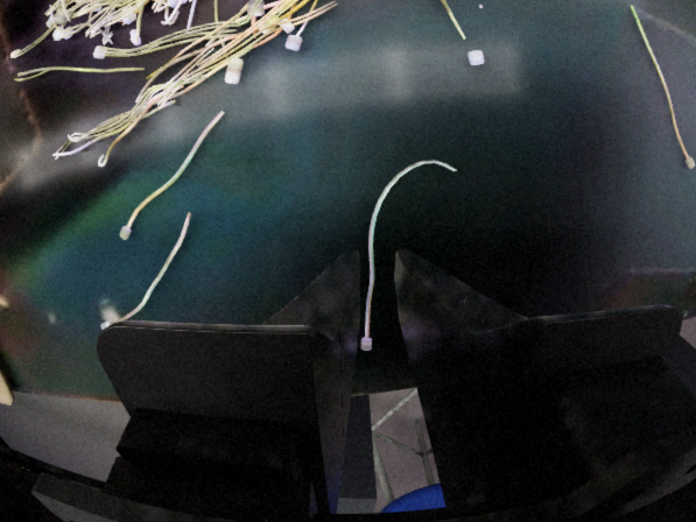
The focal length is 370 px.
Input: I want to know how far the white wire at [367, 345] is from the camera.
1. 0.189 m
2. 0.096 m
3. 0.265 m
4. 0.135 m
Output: 4.
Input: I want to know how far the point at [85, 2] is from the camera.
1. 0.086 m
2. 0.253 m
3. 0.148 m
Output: 1.
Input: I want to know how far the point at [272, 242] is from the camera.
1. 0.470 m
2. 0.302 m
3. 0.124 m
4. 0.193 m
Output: 3.
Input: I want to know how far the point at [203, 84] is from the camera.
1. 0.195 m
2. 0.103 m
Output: 2.
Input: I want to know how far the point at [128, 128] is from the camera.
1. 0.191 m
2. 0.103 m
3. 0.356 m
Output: 2.
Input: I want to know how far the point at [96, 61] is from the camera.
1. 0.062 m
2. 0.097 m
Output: 2.
